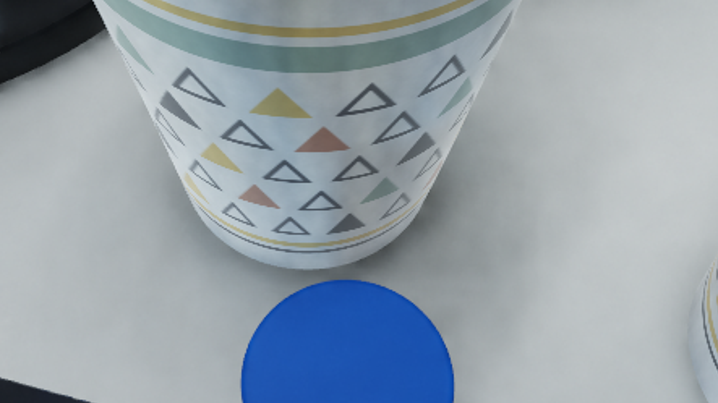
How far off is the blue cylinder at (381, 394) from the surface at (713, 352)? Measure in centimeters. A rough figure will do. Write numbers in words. Nine centimetres
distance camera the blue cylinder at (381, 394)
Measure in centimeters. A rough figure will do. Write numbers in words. Twelve centimetres
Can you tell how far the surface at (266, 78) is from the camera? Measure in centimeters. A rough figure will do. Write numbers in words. Twelve centimetres
